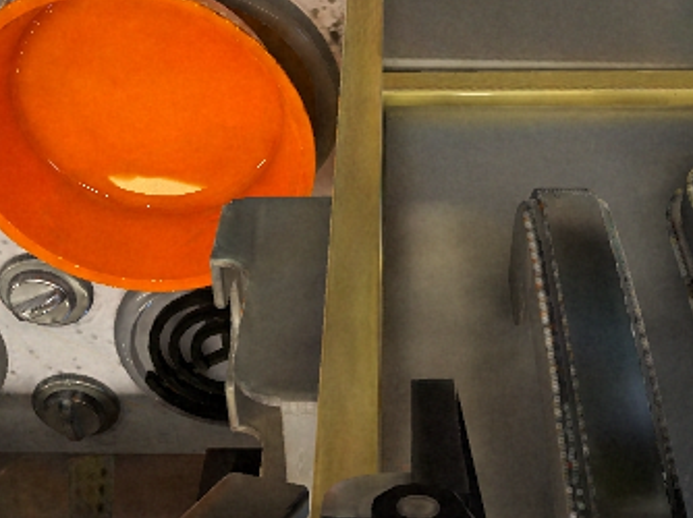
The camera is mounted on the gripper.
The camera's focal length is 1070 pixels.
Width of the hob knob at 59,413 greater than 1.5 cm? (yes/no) yes
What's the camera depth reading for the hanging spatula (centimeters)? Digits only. 58.3
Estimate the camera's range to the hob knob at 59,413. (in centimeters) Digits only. 64.9
